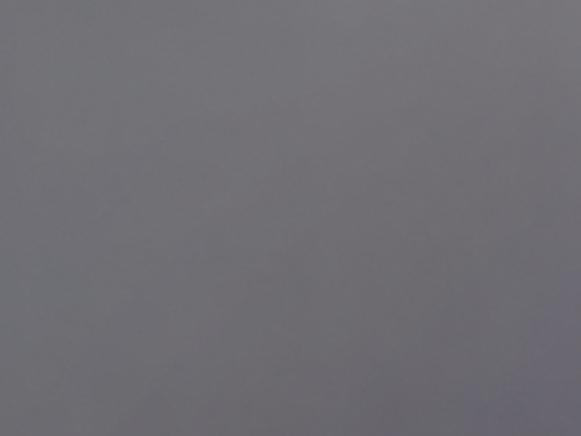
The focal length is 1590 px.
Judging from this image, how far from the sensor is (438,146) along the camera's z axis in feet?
0.361

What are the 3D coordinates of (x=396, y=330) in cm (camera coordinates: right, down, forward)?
(0.7, 0.8, 11.0)

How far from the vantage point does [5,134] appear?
0.376 ft

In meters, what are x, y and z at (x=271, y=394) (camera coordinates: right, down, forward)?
(-0.001, 0.012, 0.111)

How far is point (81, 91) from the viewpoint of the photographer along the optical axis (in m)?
0.114

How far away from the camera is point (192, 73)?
0.113 meters

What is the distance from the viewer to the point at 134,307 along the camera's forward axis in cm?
11.3

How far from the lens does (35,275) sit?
0.114 m

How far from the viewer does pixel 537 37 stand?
109mm

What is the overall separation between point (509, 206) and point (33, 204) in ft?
0.111

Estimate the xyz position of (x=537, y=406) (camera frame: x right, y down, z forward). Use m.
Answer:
(0.017, 0.013, 0.108)

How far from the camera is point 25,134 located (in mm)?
115

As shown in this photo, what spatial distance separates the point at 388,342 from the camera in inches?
4.33
